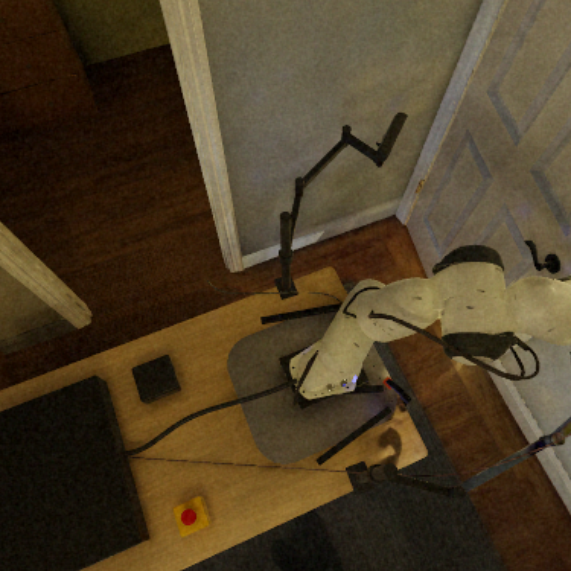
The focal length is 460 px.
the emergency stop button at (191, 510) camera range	1.18 m
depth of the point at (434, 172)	2.13 m
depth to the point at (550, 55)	1.32 m
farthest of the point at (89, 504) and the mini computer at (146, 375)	the mini computer at (146, 375)
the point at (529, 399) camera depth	2.00 m
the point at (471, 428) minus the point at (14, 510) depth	0.95 m
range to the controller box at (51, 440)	1.25 m
